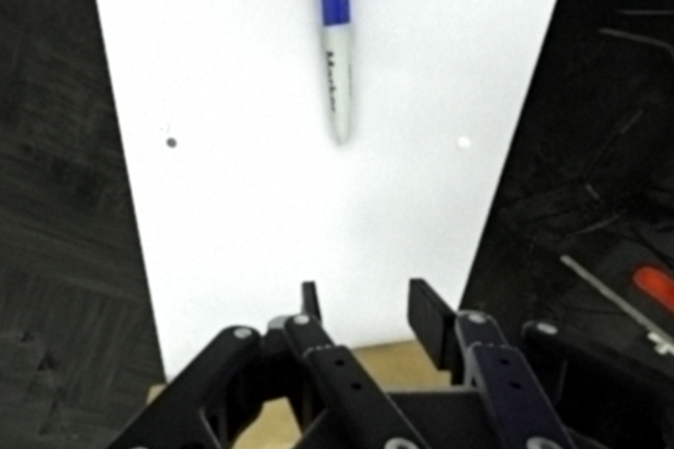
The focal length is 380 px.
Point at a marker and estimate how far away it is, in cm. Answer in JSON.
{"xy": [339, 64], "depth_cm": 24.3}
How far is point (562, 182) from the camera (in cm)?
108.4
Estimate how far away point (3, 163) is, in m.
0.905
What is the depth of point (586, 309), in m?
1.345
